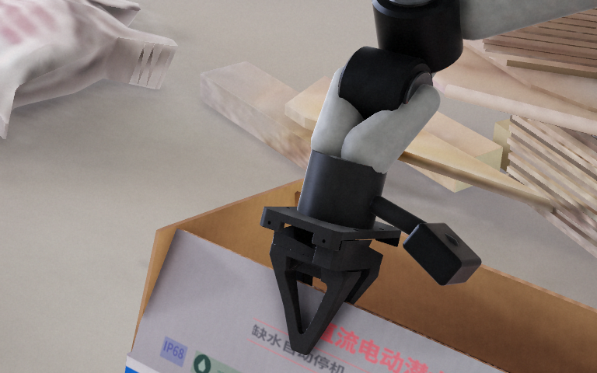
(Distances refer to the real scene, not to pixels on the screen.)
Euclidean distance the spot at (15, 55) to the spot at (558, 94) ... 0.84 m
real distance the spot at (178, 233) to the spot at (584, 179) ... 0.63 m
the spot at (523, 372) range from camera ... 1.00 m
